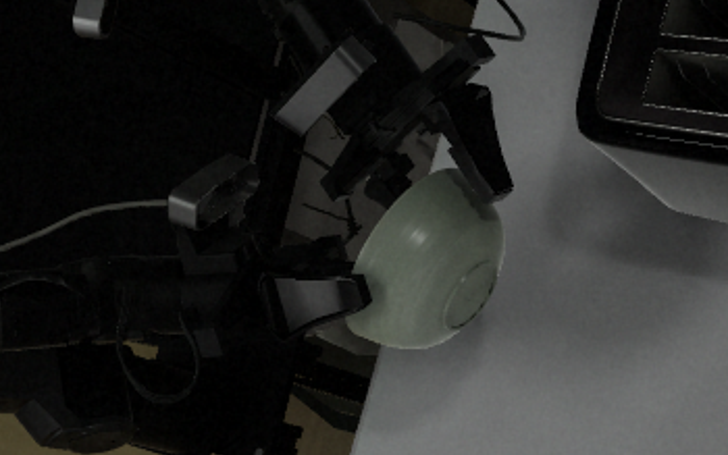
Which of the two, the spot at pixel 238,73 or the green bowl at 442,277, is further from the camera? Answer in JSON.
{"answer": "spot at pixel 238,73"}
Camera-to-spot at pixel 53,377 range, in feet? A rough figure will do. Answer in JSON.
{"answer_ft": 4}
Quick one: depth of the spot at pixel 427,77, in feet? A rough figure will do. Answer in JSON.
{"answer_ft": 3}
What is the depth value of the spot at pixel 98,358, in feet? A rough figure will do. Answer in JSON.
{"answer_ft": 4}
